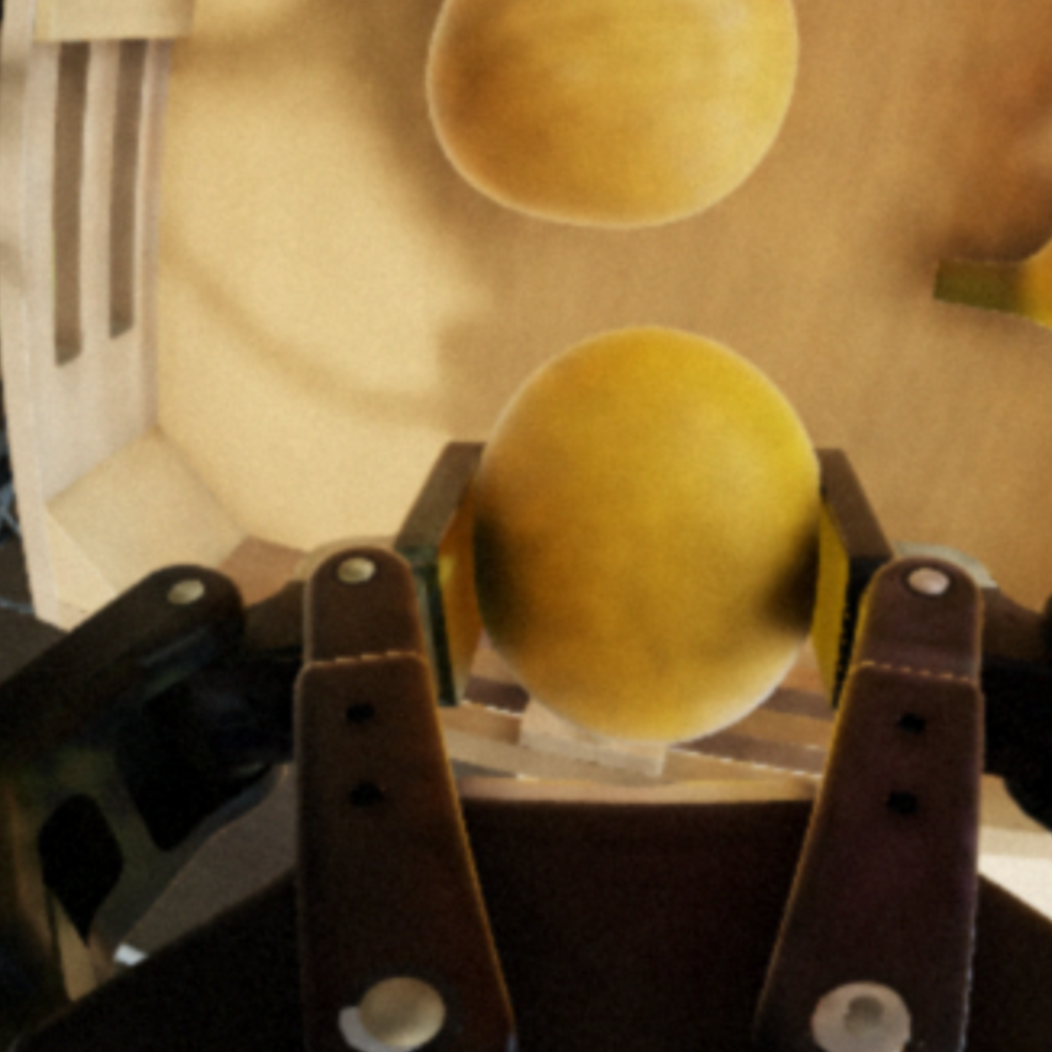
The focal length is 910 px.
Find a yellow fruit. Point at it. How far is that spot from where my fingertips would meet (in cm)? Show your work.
Where the fingertips would meet: at (649, 505), depth ≈ 14.2 cm
Yellow fruit: at (714, 514), depth ≈ 10.7 cm
Forward = object depth - fingertip depth = 10.7 - 14.2 = -3.5 cm
Right of the fingertips ≈ 0.8 cm
Down from the fingertips ≈ -0.2 cm
Distance = √(forward² + right² + down²) = √((-3.5)² + 0.8² + (-0.2)²) = 3.6 cm
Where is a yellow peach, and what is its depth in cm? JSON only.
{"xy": [595, 127], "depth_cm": 12.4}
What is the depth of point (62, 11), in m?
0.131
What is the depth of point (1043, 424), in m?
0.192
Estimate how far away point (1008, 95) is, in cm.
16.6
